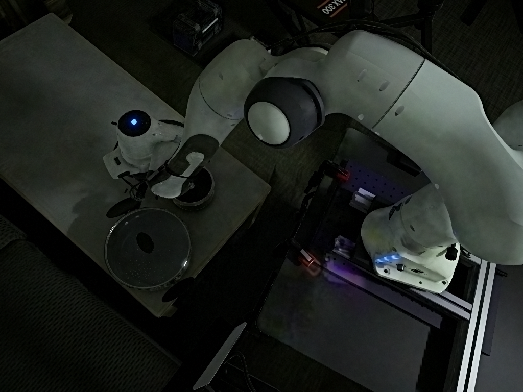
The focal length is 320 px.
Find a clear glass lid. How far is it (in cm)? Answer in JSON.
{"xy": [133, 257], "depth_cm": 85.9}
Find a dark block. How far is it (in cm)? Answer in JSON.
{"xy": [182, 29], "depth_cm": 171.9}
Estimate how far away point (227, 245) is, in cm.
149.2
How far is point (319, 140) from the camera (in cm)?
178.6
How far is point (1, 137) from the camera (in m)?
1.055
